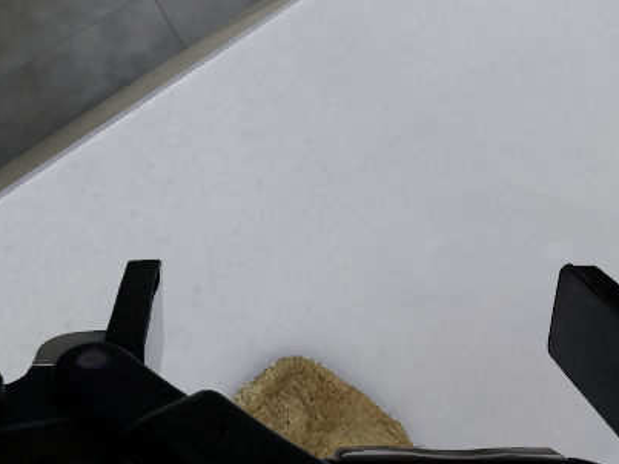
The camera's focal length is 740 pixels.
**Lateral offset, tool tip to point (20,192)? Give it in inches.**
5.2 inches left

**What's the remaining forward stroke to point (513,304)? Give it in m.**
0.325 meters

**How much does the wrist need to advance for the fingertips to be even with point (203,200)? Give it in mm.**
257 millimeters

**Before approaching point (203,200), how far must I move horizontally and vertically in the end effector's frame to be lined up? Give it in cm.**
3.6 centimeters left and 7.3 centimeters down

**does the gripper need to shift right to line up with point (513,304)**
yep

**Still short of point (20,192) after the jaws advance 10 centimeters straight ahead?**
yep

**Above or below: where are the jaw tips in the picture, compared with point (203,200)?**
below

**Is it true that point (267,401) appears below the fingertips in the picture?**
yep

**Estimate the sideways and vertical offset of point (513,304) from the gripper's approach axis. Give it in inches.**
7.4 inches right and 7.0 inches down

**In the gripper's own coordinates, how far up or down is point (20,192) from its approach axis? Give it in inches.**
2.1 inches down

